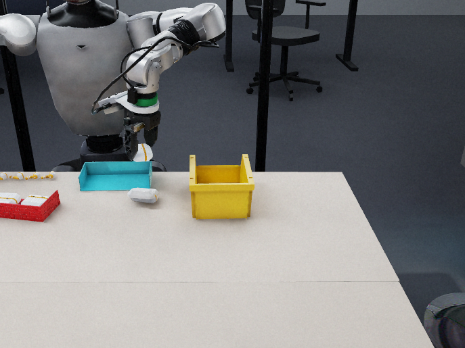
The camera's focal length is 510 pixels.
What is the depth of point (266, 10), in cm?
190.6
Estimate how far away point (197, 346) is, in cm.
67.1
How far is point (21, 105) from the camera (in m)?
2.03
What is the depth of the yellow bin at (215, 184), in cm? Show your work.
Actual span ≈ 11.9 cm
Edges: (189, 187), (254, 186)
Span in the image = sqrt((254 - 189)^2 + (187 - 186)^2) = 65 px
Depth = focal length * actual span / span in the image = 510 * 11.9 / 65 = 93.4 cm
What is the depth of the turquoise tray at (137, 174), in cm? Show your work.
Actual span ≈ 15.4 cm
Edges: (78, 177), (152, 174)
Span in the image = sqrt((152 - 78)^2 + (177 - 174)^2) = 74 px
Depth = focal length * actual span / span in the image = 510 * 15.4 / 74 = 106.1 cm
